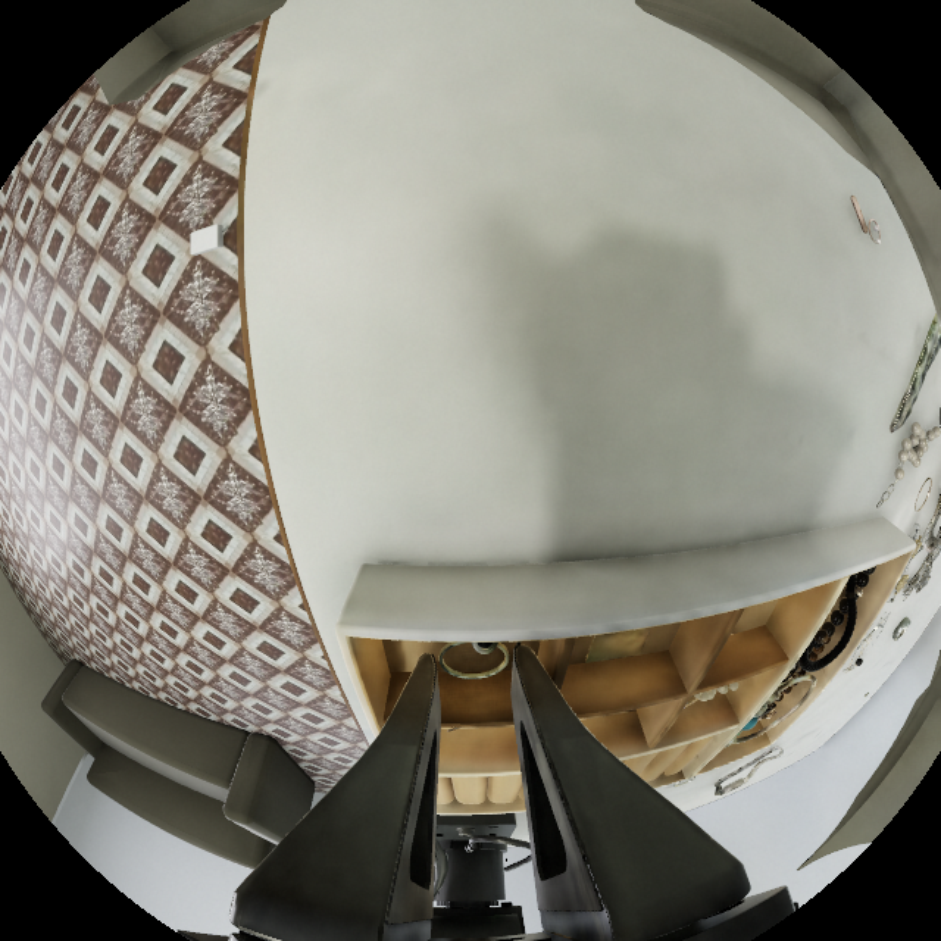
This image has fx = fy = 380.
(1) Please give the three-axis offset from the jaws to the long metallic jewelry @ column 893, row 427.
Solution: Shift 15.5 centimetres to the right, 6.8 centimetres up and 1.0 centimetres forward.
